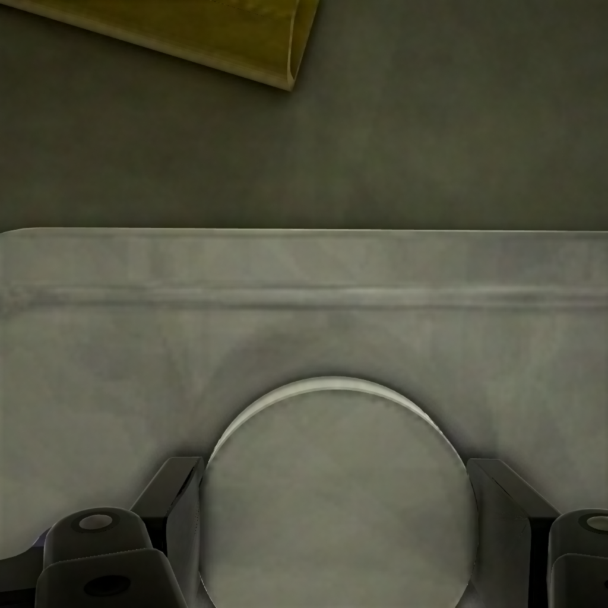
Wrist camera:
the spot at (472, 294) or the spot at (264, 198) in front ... the spot at (472, 294)
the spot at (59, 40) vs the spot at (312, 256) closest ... the spot at (312, 256)
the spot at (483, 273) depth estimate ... 12.7 cm
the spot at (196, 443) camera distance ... 13.2 cm
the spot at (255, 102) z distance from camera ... 17.6 cm
